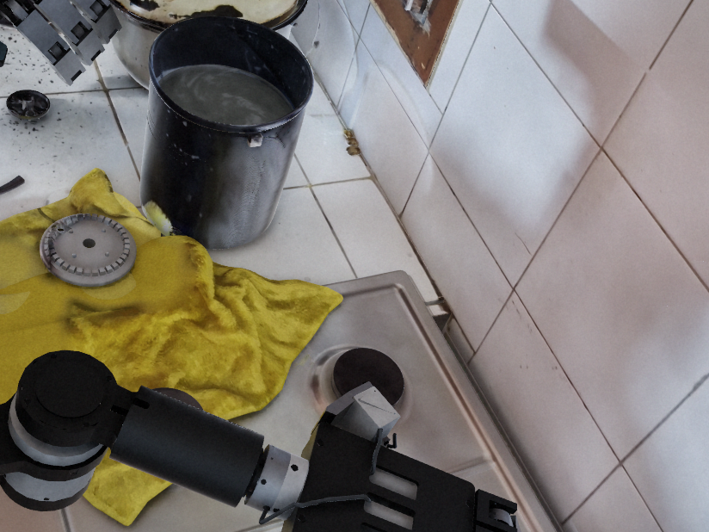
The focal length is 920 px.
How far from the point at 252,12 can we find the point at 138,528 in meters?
0.600

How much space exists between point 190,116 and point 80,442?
1.334 feet

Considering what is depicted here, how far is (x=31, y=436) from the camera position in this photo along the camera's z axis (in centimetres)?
58.5

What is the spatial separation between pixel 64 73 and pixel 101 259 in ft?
0.722

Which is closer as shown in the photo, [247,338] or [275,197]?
[247,338]

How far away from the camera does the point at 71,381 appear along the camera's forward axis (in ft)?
1.931

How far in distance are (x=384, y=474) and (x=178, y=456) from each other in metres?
0.146

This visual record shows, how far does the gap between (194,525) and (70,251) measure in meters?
0.325

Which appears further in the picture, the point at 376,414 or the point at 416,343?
the point at 416,343

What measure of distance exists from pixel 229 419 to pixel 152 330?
4.75 inches

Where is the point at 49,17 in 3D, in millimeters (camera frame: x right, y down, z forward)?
(-322, -262, 967)

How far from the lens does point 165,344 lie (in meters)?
0.923

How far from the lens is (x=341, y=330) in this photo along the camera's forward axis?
1008 millimetres

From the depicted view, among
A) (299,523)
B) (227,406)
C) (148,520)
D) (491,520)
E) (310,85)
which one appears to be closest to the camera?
(299,523)

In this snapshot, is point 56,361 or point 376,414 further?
point 376,414

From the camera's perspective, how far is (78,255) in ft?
3.165

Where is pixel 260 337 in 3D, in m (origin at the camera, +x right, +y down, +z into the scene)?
(-0.097, 0.073, 0.947)

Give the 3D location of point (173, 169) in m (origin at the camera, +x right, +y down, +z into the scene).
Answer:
(-0.189, -0.101, 0.959)

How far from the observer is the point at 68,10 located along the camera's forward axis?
0.972m

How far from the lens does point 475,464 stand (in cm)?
93.9

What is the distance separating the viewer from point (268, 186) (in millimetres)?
994

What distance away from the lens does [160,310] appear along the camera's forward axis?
3.085 ft

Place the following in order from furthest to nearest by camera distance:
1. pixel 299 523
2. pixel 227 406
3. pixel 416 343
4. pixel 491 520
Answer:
pixel 416 343
pixel 227 406
pixel 491 520
pixel 299 523
